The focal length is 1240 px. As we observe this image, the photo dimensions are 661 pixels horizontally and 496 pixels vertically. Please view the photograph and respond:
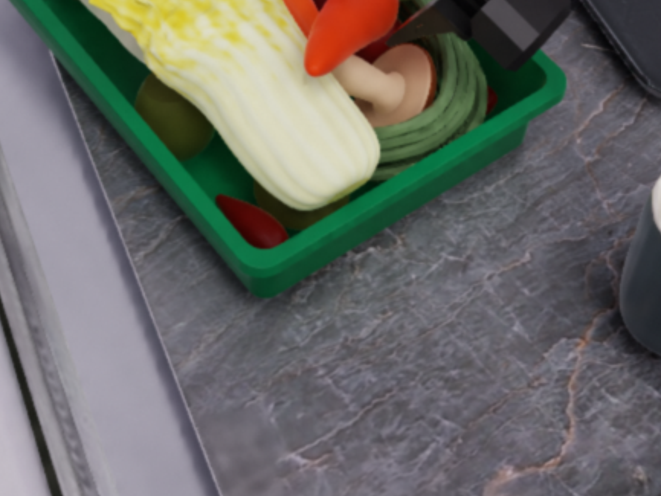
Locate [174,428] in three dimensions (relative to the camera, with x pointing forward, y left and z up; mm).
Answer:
(831, 103, -120)

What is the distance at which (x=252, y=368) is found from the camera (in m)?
0.719

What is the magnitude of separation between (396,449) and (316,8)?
0.280 metres

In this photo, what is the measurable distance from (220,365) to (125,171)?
152 mm

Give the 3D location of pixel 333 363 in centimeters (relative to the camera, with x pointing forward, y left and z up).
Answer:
(72.3, -0.2, -6.8)

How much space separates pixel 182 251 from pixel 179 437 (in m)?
0.141

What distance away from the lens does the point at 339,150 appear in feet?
2.314

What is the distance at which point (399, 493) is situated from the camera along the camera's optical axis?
0.681 m

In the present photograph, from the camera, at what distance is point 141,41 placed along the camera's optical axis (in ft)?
2.257

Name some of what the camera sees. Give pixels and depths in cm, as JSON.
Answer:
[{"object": "orange red vegetable", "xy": [350, 2], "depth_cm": 74.2}]

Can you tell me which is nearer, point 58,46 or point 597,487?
point 597,487

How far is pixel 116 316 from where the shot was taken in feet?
2.872

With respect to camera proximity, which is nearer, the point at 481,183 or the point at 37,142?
the point at 481,183

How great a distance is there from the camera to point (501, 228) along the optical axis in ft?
2.559

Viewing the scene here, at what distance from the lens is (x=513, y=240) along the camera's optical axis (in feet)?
2.544

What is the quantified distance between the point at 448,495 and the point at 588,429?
93 mm

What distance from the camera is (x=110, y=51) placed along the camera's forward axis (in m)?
0.841
